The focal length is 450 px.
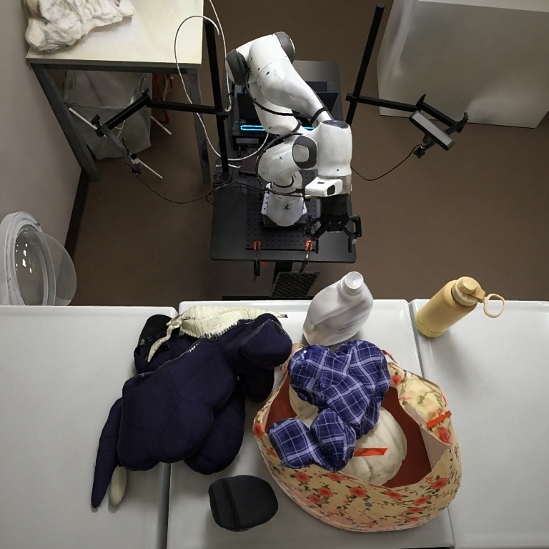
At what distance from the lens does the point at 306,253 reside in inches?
72.41

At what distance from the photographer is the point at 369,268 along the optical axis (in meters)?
2.701

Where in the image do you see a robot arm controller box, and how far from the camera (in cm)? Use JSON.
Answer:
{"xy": [253, 138], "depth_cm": 199.6}

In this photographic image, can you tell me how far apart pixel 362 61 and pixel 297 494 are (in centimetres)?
141.3

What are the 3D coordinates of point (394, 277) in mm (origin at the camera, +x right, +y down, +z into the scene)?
(715, 15, 2682)

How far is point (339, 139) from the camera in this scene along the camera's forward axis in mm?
1105

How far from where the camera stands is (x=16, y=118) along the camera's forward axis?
2.007 m

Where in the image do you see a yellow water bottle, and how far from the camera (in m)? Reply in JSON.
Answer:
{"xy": [429, 316], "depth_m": 1.226}

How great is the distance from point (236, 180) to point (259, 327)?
1.038m

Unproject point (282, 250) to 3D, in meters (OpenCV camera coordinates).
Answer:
(0.034, -0.098, 1.839)

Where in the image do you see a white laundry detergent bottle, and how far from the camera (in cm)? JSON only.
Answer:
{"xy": [342, 319], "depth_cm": 111.3}

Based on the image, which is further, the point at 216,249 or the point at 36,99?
the point at 36,99

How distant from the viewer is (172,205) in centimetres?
283.8

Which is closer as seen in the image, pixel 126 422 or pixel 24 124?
pixel 126 422

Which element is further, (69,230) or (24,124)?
(69,230)

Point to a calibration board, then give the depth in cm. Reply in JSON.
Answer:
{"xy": [287, 286], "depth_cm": 218.7}

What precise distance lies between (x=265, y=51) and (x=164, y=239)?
5.480 ft

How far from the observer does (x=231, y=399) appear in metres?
1.107

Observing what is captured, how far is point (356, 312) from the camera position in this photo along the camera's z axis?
110.2 cm

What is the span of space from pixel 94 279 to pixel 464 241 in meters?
2.252

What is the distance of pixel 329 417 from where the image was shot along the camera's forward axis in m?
0.901

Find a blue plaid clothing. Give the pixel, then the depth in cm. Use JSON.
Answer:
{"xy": [360, 387], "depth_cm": 100.9}
